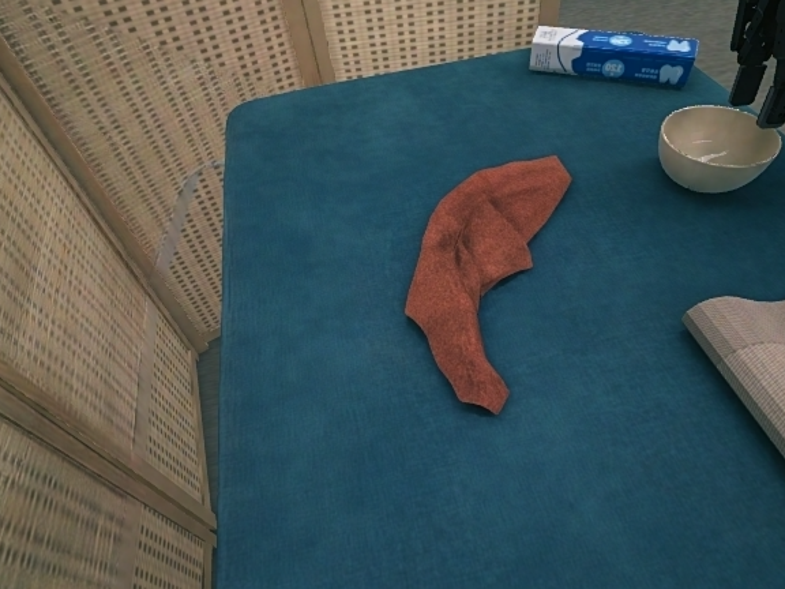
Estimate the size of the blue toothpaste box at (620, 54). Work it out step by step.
Actual span ≈ 22.1 cm
Opposite edges: (531, 45), (693, 63)
Apparent span = √((693 − 531)² + (63 − 45)²) = 163 px
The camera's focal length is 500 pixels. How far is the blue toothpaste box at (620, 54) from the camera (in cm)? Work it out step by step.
Depth = focal length × actual span ÷ apparent span = 500 × 22.1 ÷ 163 = 67.8 cm
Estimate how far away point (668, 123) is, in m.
0.581
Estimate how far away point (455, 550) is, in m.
0.360
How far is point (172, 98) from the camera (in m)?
0.947
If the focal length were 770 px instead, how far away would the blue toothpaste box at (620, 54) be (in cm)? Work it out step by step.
Depth = focal length × actual span ÷ apparent span = 770 × 22.1 ÷ 163 = 104.4 cm
